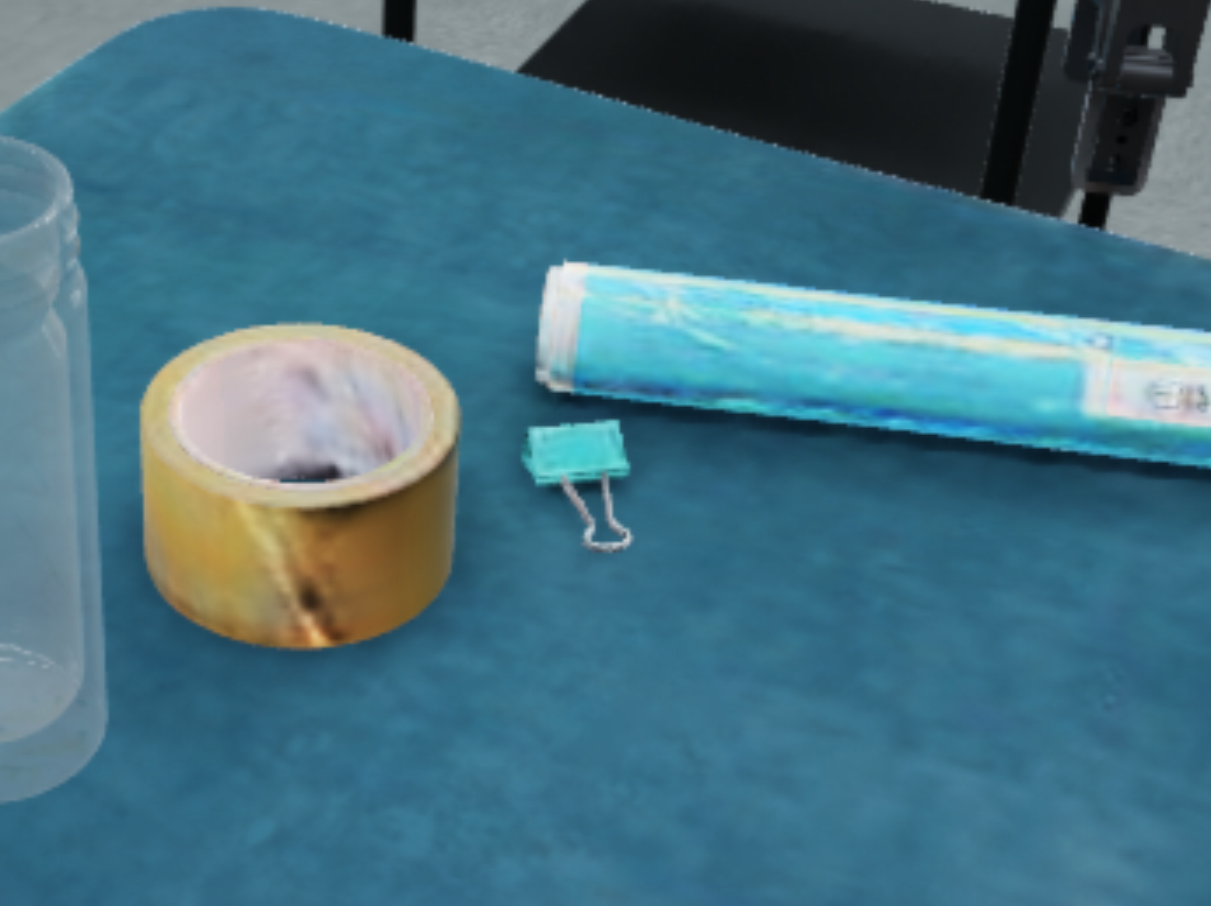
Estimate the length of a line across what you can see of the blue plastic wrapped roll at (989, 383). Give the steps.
Actual size ≈ 4.4 cm
Endpoints: (983, 440), (998, 312)
Size in the image = sqrt((998 - 983)^2 + (440 - 312)^2) = 129 px
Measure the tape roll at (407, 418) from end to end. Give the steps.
Actual size ≈ 9.8 cm
Endpoints: (144, 486), (458, 486)
Size in the image = 458 - 144 = 314 px
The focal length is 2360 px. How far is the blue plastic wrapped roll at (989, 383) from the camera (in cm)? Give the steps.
Depth = focal length * actual size / size in the image = 2360 * 4.4 / 129 = 80.5 cm
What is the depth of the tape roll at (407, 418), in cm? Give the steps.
Depth = focal length * actual size / size in the image = 2360 * 9.8 / 314 = 73.7 cm
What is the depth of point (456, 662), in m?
0.730
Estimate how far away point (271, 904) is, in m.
0.647
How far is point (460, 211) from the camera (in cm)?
95.6
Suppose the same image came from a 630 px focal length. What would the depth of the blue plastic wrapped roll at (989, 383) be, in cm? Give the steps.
Depth = focal length * actual size / size in the image = 630 * 4.4 / 129 = 21.5 cm
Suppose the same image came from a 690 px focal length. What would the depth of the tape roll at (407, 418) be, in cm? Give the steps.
Depth = focal length * actual size / size in the image = 690 * 9.8 / 314 = 21.5 cm
